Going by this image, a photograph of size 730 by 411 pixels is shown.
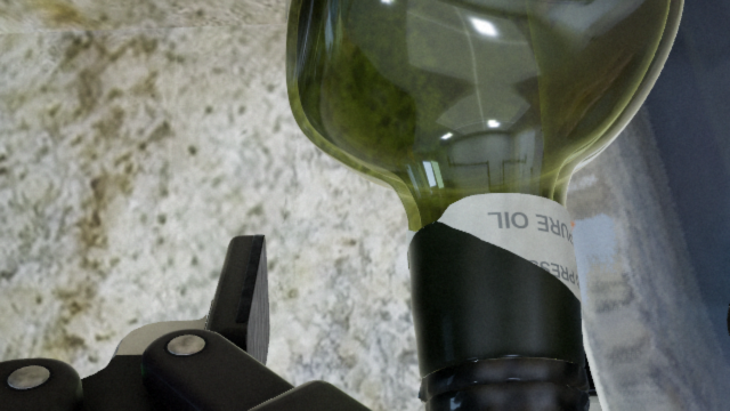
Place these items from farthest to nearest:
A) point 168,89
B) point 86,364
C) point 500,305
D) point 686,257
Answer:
point 168,89 → point 86,364 → point 686,257 → point 500,305

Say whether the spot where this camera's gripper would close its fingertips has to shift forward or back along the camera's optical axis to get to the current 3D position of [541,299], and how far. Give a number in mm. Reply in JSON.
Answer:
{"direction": "back", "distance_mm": 23}

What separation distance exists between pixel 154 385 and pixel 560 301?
75 millimetres

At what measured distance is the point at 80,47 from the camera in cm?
51.7

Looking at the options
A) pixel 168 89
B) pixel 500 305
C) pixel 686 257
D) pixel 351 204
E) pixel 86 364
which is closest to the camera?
pixel 500 305

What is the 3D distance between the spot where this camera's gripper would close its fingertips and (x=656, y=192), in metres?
0.10

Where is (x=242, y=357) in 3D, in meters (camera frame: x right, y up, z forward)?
(-0.016, -0.020, 0.109)

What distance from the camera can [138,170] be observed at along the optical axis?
1.582 feet

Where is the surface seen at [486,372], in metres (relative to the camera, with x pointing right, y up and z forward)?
(0.021, -0.028, 0.144)

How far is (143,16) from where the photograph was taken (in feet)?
1.68

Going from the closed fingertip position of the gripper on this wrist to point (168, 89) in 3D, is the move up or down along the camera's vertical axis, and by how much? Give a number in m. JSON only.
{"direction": "up", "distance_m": 0.078}

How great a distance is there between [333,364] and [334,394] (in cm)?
34.6

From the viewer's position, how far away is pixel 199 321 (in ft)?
0.42

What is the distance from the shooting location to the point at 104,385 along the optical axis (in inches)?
4.46

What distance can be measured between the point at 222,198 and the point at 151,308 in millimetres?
72

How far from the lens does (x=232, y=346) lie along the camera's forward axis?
0.11 metres

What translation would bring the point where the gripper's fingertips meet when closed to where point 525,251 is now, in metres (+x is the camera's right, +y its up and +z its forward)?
(0.003, 0.001, -0.020)

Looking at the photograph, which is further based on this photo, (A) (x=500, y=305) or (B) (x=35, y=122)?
(B) (x=35, y=122)

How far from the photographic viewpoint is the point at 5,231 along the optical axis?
0.47 metres

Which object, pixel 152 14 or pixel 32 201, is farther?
pixel 152 14

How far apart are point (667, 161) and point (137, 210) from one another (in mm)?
313

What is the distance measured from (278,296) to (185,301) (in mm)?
49

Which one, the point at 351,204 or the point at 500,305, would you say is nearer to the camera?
the point at 500,305

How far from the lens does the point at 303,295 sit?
1.478ft

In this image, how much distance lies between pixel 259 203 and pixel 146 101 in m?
0.10

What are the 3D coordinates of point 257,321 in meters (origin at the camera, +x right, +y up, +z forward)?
(-0.017, -0.019, 0.137)

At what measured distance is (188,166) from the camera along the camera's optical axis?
1.584 ft
